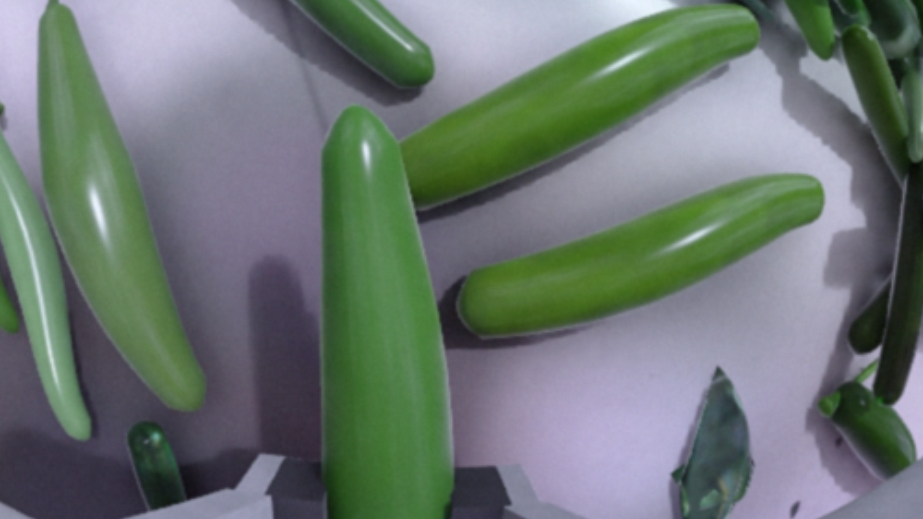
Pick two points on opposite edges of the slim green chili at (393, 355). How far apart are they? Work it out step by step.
Actual span ≈ 1.8 cm
Edges: (321, 355), (444, 355)
Span in the image = 444 − 321 = 123 px
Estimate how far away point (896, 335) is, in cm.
8.7
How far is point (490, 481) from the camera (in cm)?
6.9
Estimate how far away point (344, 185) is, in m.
0.061
